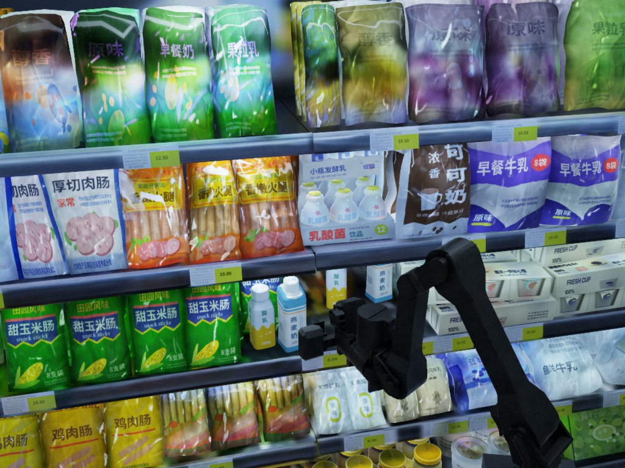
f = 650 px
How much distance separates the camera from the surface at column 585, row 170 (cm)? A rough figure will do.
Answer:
127 cm
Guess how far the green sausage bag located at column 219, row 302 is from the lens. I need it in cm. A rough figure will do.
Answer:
127 cm
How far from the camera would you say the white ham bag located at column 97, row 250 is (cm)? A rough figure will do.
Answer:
116 cm
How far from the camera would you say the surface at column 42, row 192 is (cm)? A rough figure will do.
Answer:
116 cm
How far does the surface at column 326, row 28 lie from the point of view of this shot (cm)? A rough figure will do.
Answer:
114 cm
